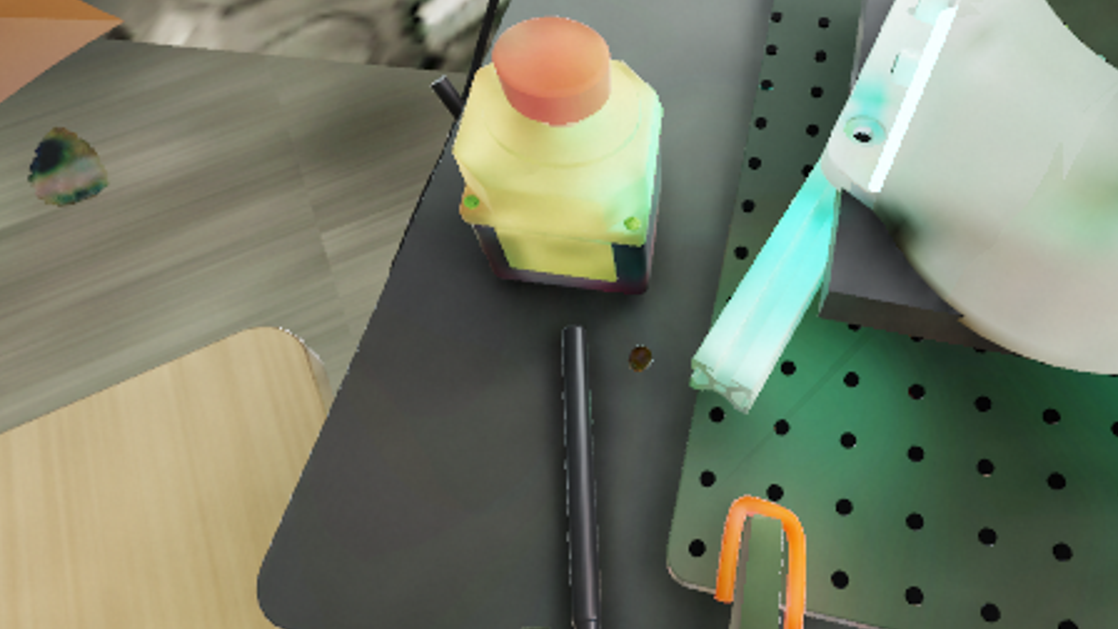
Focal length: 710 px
<question>Can you tell how far the pen is from the camera?
A. 21 centimetres
B. 30 centimetres
C. 15 centimetres</question>
<answer>B</answer>
<question>How far from the stop button located at (x=560, y=213) is the pen located at (x=575, y=360)?
A. 2 centimetres
B. 4 centimetres
C. 11 centimetres
D. 6 centimetres</question>
<answer>D</answer>
<question>Jaw opening for the stop button?
A. 4 centimetres
B. 8 centimetres
C. 2 centimetres
D. 1 centimetre</question>
<answer>B</answer>
<question>Could you estimate how far the stop button is from the camera?
A. 242 centimetres
B. 56 centimetres
C. 117 centimetres
D. 27 centimetres</question>
<answer>D</answer>
